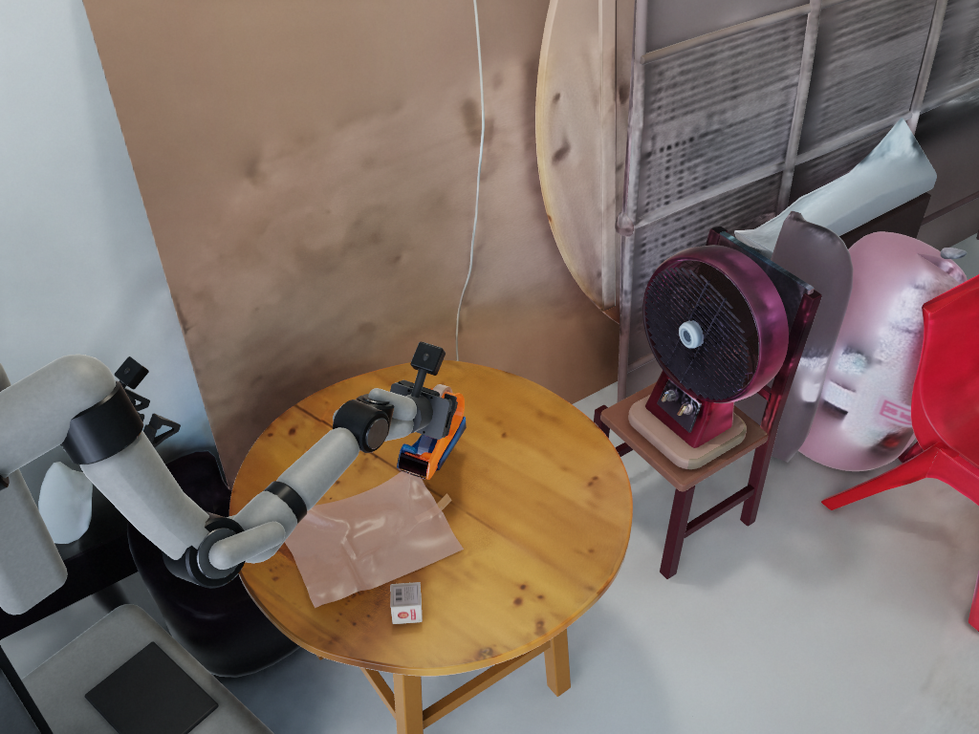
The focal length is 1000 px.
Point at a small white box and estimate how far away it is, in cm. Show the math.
Location: (406, 599)
Opposite edges: (405, 583), (407, 623)
Apparent size = sqrt((407 - 405)**2 + (623 - 583)**2) = 40 px
Real size ~ 5.9 cm
Distance = focal length * real size / apparent size = 1000 * 5.9 / 40 = 147.5 cm
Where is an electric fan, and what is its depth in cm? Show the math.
Location: (725, 304)
Opposite edges: (696, 468), (725, 246)
Apparent size = sqrt((725 - 696)**2 + (468 - 246)**2) = 224 px
Real size ~ 45.6 cm
Distance = focal length * real size / apparent size = 1000 * 45.6 / 224 = 203.6 cm
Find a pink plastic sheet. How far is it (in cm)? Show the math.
Location: (394, 514)
Opposite edges: (297, 566), (437, 507)
Apparent size = sqrt((437 - 297)**2 + (566 - 507)**2) = 152 px
Real size ~ 24.3 cm
Distance = focal length * real size / apparent size = 1000 * 24.3 / 152 = 159.9 cm
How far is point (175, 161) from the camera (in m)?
1.689
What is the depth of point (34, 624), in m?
2.145
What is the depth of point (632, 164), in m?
2.121
